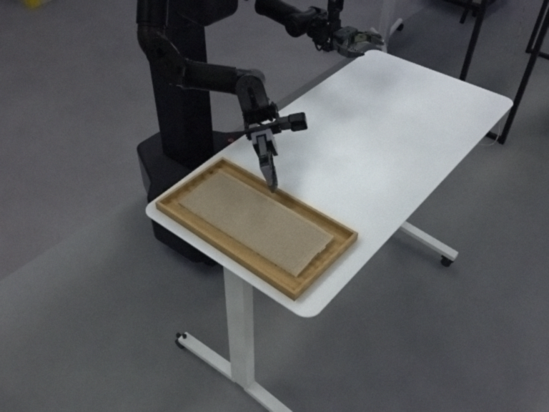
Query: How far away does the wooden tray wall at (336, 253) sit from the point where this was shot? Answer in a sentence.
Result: Along the camera's viewing axis, the wooden tray wall at (336, 253) is 1.40 m out.
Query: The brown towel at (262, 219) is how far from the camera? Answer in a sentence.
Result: In camera coordinates, the brown towel at (262, 219) has a depth of 1.48 m.
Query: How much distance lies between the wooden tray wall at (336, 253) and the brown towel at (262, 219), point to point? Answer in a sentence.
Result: The Euclidean distance from the wooden tray wall at (336, 253) to the brown towel at (262, 219) measures 0.22 m.
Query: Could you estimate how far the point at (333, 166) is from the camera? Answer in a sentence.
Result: Measured from the camera, the point at (333, 166) is 1.69 m away.
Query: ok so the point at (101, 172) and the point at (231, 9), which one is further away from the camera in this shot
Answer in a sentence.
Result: Seen from the camera, of the point at (101, 172) and the point at (231, 9) the further one is the point at (101, 172).
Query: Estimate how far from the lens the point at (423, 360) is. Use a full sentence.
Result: The distance from the camera to the point at (423, 360) comes out to 2.12 m.
